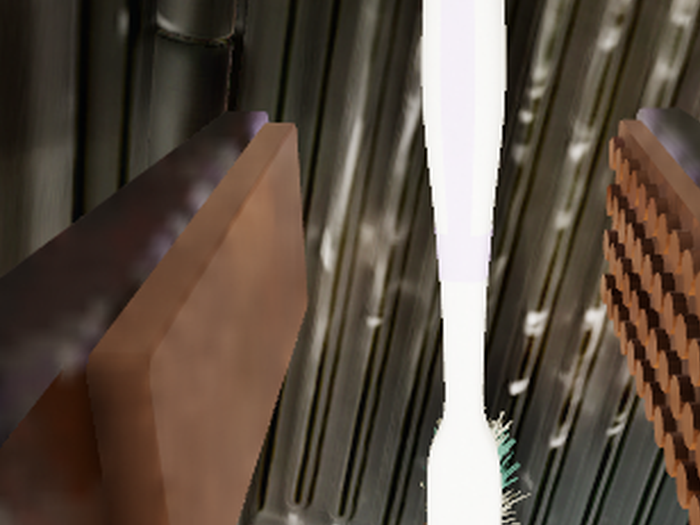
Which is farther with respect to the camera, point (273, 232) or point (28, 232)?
point (28, 232)

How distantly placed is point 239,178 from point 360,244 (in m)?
0.090

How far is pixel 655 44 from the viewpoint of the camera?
14.2 cm

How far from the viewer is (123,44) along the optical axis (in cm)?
14.8

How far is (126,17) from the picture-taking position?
0.147 m

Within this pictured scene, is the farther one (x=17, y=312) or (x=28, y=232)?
(x=28, y=232)

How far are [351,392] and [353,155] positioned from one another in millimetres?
45

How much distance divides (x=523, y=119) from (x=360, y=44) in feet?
0.093

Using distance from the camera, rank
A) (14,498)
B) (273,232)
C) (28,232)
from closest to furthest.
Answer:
1. (14,498)
2. (273,232)
3. (28,232)

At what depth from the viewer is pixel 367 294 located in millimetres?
171

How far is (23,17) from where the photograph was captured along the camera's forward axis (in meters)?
0.138

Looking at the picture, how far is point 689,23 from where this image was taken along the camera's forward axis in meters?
0.139

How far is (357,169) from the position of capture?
6.33 inches

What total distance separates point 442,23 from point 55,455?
0.100 meters

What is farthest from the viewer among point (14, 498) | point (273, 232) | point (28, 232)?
point (28, 232)

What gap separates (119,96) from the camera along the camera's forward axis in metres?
0.152

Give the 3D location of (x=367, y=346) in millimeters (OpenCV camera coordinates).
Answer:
(3, 15, 172)

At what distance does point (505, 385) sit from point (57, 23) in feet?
0.302

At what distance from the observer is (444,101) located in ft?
0.446

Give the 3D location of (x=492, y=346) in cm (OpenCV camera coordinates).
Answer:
(2.5, 1.5, 16.8)

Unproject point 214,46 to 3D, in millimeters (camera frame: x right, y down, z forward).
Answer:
(-20, -33, 150)
